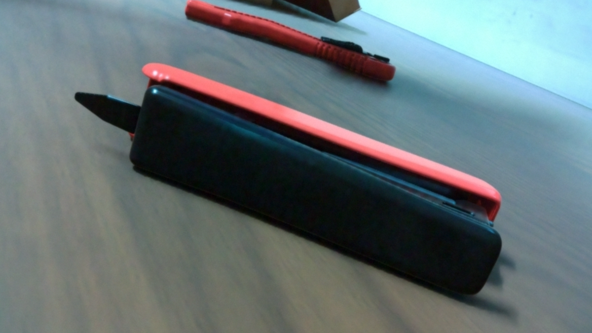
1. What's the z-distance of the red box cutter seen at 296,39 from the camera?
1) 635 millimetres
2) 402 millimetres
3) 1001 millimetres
2
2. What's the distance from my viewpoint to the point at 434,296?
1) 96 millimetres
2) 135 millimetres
2
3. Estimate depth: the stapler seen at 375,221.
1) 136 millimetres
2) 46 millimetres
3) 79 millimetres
1
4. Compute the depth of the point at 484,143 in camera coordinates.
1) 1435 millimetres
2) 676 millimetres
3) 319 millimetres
3
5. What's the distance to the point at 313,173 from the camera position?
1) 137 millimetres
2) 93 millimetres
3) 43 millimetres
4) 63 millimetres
1
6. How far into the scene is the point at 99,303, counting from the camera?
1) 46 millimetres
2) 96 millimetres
2
